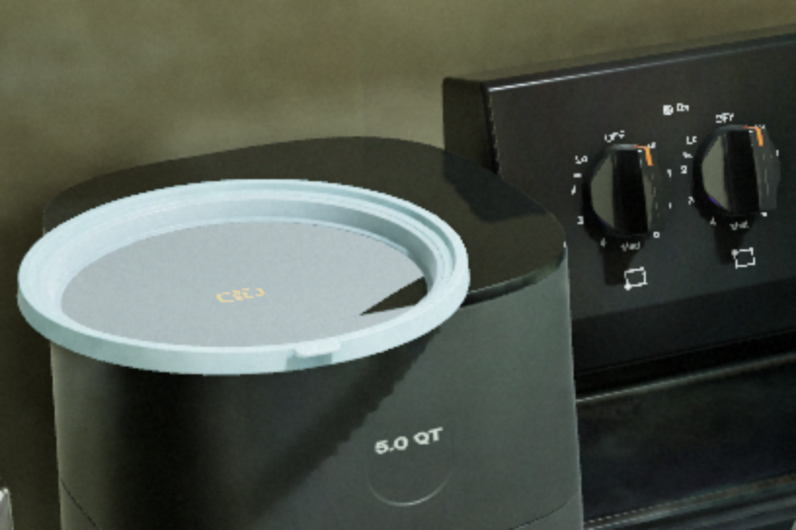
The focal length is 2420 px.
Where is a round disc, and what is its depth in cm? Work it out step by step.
Location: (118, 289)
Opposite edges: (17, 276), (468, 276)
Size in the image = 468 - 17 = 451 px
True size ≈ 22.2 cm
Depth = focal length × true size / size in the image = 2420 × 22.2 / 451 = 119.1 cm
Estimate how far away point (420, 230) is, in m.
1.24
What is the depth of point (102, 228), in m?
1.25
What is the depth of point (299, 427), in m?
1.18
